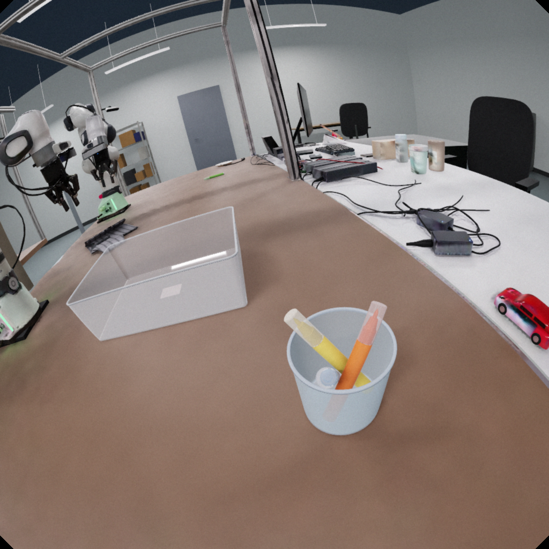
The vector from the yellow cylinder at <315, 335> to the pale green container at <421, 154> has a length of 0.955 meters.
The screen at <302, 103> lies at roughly 1.235 meters from the camera.
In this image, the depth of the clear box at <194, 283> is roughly 0.369 meters.
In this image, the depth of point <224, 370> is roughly 0.318 meters.
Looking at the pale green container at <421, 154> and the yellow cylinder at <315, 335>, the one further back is the pale green container.
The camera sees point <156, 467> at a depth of 0.211 meters.
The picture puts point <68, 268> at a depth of 0.789 meters.
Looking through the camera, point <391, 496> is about 0.154 meters away.
